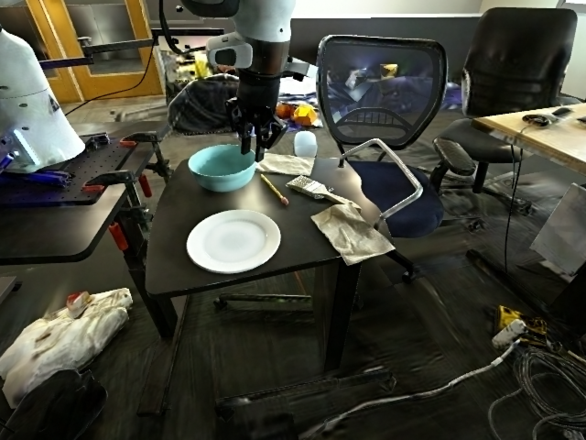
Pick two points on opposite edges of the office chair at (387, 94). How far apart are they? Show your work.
Real span: about 52.4 cm
Opposite edges: (317, 94), (444, 94)
Span in the image = 444 - 317 = 127 px
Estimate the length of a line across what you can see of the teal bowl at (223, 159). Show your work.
Real span: about 17.1 cm
Opposite edges: (189, 168), (255, 168)
Span in the image = 255 - 189 = 66 px
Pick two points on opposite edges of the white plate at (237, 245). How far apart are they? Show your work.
Real span: about 18.8 cm
Opposite edges: (187, 241), (280, 241)
Span in the image = 280 - 187 = 93 px
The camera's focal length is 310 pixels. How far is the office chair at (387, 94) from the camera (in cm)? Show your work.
Depth = focal length * real span / span in the image = 310 * 52.4 / 127 = 127.9 cm
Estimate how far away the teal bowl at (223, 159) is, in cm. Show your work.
Depth = focal length * real span / span in the image = 310 * 17.1 / 66 = 80.3 cm
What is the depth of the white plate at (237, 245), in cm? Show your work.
Depth = focal length * real span / span in the image = 310 * 18.8 / 93 = 62.7 cm
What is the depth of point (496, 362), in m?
1.096
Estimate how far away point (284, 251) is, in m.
0.613
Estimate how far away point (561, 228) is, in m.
1.158
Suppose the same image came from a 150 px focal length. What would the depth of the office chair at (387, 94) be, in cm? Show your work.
Depth = focal length * real span / span in the image = 150 * 52.4 / 127 = 61.9 cm
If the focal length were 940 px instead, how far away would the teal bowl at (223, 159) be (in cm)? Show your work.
Depth = focal length * real span / span in the image = 940 * 17.1 / 66 = 243.5 cm
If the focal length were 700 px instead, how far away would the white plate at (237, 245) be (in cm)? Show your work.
Depth = focal length * real span / span in the image = 700 * 18.8 / 93 = 141.5 cm
